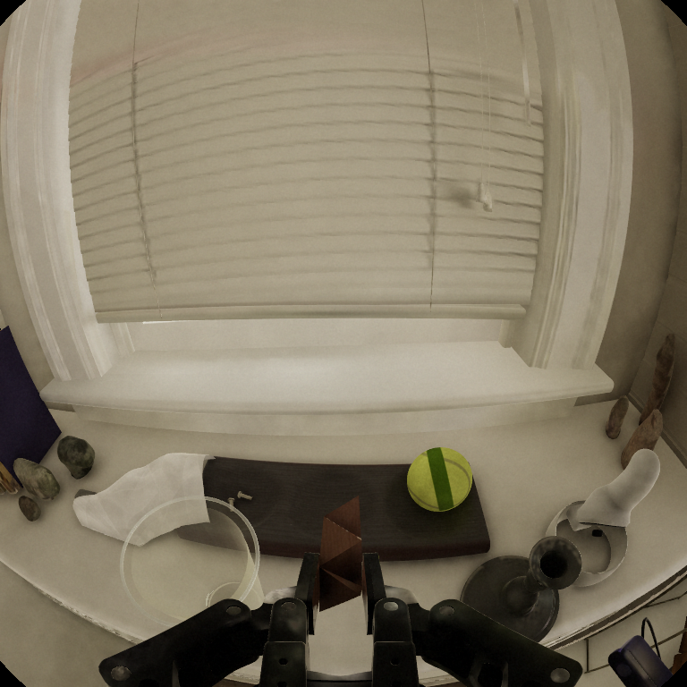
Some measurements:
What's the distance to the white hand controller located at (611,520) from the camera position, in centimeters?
18.2 centimeters, roughly.
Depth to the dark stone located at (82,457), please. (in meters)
Close to 0.301 meters.
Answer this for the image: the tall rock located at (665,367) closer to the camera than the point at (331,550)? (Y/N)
N
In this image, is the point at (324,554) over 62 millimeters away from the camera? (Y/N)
Y
